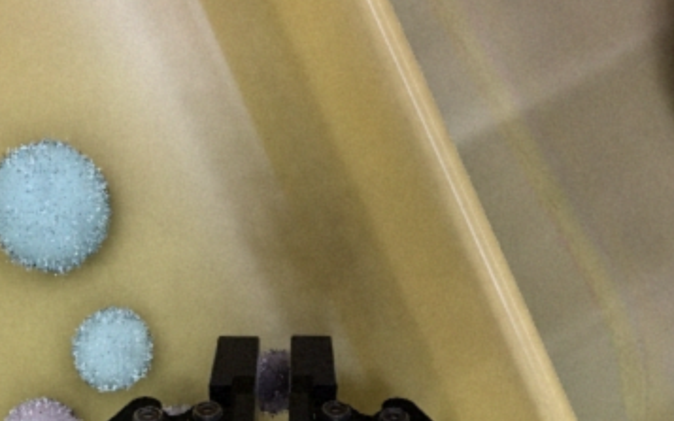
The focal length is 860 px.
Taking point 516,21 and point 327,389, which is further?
point 516,21

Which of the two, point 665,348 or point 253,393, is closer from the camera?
point 253,393

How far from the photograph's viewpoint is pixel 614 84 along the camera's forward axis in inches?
8.59

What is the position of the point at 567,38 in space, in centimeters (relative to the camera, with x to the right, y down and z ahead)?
(5.6, -4.2, 21.9)

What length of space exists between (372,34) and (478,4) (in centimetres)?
7.9

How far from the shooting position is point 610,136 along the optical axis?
0.712ft

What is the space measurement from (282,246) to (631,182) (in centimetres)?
8.7

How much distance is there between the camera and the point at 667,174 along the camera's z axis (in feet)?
0.711

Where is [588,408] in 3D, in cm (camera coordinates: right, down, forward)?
(6.1, 4.8, 21.0)

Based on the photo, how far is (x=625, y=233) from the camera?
0.705ft

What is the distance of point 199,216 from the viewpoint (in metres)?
0.207

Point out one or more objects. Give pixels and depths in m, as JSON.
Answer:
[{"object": "small light blue pom pom", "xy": [102, 344], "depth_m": 0.186}, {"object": "large light blue pom pom", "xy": [25, 201], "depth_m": 0.180}]

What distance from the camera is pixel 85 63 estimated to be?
209 millimetres

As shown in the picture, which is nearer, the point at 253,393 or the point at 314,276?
the point at 253,393

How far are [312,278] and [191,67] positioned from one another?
0.193 feet

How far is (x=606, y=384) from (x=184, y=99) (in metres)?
0.124

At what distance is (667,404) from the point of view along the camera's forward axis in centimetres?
21.1

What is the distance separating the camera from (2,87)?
208mm
